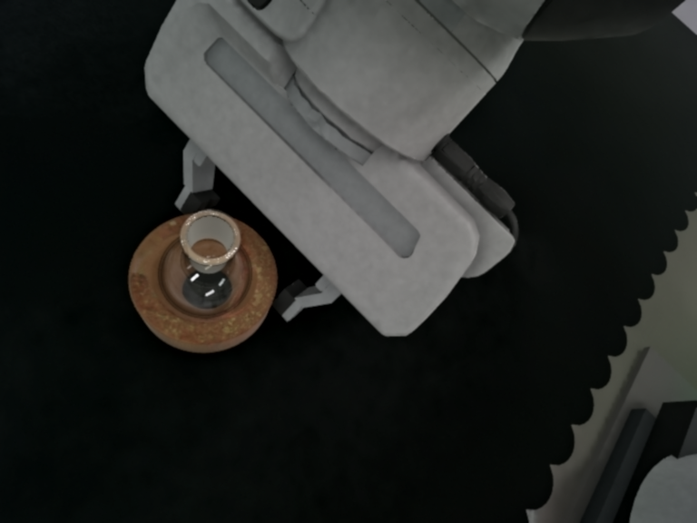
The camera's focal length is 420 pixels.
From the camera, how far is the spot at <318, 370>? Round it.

approx. 26 cm

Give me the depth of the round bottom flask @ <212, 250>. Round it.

approx. 25 cm

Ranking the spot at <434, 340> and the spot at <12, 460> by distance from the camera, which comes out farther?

the spot at <434, 340>

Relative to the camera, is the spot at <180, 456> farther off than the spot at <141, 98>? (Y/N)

N

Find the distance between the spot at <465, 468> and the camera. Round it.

approx. 27 cm

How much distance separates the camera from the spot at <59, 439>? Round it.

approx. 21 cm

